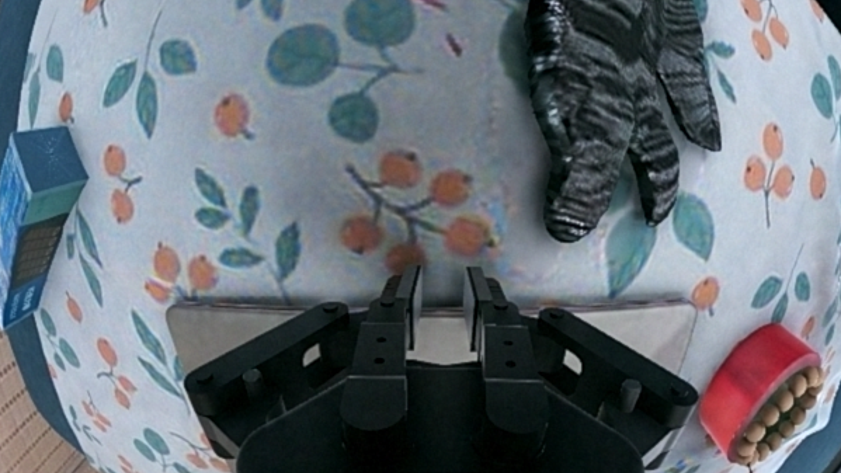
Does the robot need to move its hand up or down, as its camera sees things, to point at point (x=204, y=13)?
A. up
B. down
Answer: A
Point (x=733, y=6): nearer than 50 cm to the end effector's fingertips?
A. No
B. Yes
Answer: B
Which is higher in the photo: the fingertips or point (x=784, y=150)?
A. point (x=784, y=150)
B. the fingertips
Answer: A
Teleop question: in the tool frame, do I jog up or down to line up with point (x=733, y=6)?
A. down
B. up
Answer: B
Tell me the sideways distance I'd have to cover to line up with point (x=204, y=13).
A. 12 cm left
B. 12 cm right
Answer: A
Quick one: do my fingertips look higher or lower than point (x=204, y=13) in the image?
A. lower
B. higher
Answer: A
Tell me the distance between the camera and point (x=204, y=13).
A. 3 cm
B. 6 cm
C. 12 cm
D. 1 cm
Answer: C
